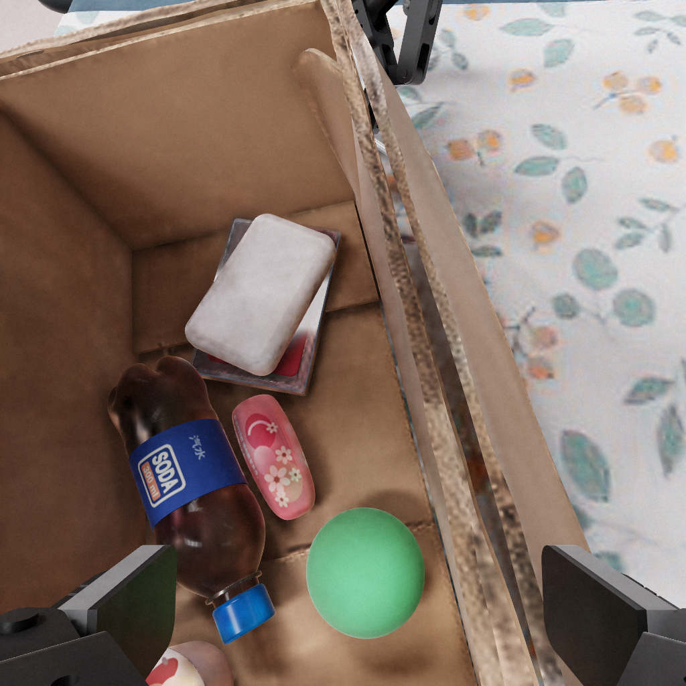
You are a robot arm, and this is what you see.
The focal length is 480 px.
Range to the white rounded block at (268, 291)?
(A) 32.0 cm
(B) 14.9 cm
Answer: A
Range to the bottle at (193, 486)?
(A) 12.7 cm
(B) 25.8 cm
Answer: B
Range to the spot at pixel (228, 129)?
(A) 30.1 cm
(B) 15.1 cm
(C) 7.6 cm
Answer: A
